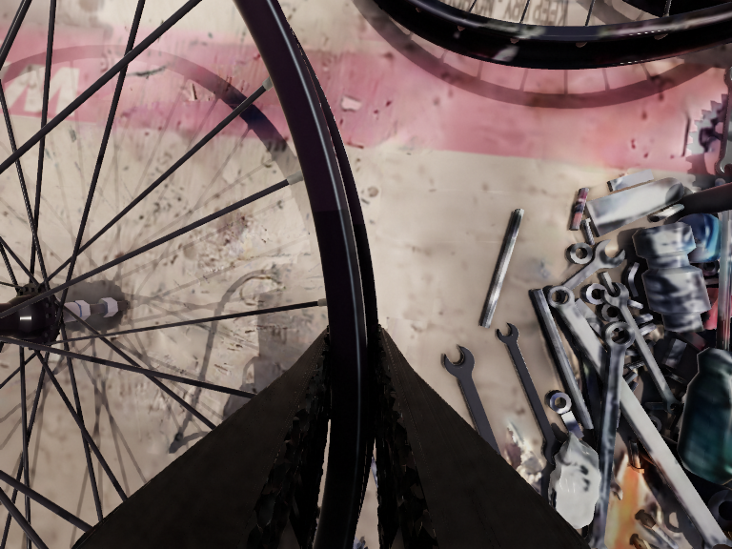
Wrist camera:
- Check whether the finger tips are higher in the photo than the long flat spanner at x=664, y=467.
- Yes.
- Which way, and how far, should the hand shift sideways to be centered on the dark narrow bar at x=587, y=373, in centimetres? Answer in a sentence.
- With respect to the gripper tips, the lateral displacement of the dark narrow bar at x=587, y=373 is 21.9 centimetres to the right.
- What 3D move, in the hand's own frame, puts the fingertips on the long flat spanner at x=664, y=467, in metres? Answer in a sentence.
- The hand-frame displacement from the fingertips to the long flat spanner at x=664, y=467 is 0.268 metres to the right, 0.170 metres down and 0.011 metres forward.
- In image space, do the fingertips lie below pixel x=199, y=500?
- No.
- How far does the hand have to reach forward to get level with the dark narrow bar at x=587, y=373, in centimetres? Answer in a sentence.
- In the gripper's forward direction, the gap from the tips to the dark narrow bar at x=587, y=373 measures 6.5 centimetres.
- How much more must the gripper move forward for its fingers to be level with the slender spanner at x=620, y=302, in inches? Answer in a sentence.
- To be level with the slender spanner at x=620, y=302, the gripper must still advance 3.7 inches.
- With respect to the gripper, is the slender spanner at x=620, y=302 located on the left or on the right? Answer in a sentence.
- In the photo, the slender spanner at x=620, y=302 is found to the right of the gripper.
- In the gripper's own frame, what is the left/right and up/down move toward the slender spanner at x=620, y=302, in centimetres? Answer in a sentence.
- Aligning the claw with the slender spanner at x=620, y=302 in the tool frame takes 24.5 centimetres to the right and 5.2 centimetres down.
